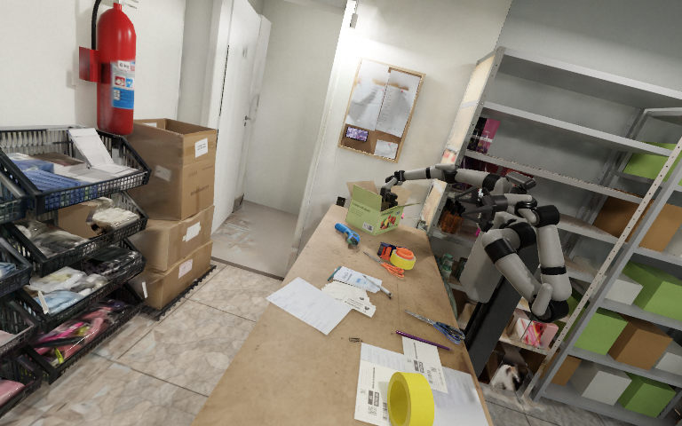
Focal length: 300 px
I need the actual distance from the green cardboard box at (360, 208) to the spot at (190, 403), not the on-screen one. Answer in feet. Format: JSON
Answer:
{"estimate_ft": 4.2}
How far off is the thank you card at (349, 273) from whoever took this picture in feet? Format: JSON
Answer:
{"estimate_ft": 3.6}
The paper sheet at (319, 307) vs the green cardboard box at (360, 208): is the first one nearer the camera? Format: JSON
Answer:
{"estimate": true}
